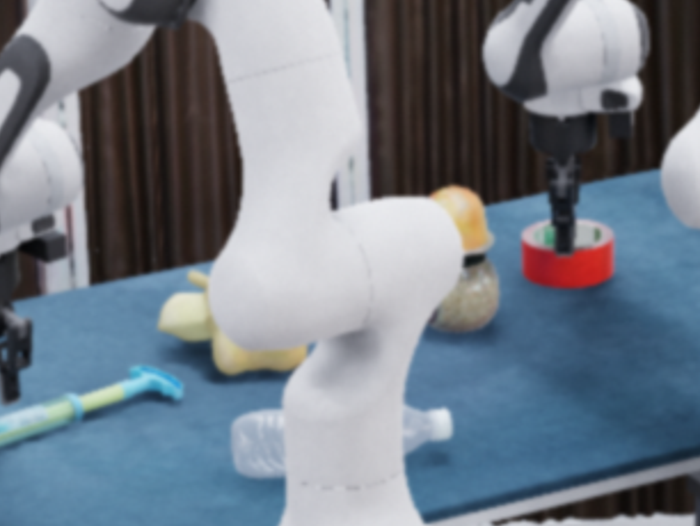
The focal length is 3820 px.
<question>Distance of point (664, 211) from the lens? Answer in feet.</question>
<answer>15.1 feet</answer>
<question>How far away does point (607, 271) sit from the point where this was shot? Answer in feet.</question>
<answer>14.4 feet</answer>
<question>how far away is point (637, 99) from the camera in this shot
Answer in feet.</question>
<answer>14.0 feet</answer>
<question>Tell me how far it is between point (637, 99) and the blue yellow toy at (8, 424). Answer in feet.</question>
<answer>2.6 feet</answer>
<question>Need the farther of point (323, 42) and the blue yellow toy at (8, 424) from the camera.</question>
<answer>the blue yellow toy at (8, 424)</answer>
